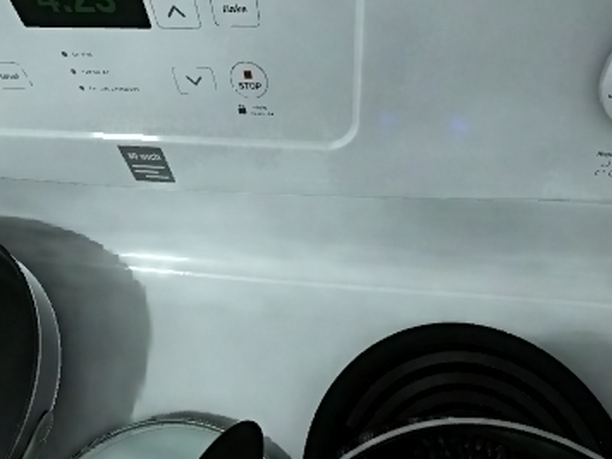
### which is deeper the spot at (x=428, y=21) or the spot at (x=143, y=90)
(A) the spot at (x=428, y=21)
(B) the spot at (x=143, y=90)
(B)

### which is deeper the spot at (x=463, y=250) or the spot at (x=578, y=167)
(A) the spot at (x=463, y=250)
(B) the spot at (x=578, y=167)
(A)

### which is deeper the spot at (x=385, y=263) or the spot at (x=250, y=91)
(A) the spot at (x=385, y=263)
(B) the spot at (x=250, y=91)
(A)

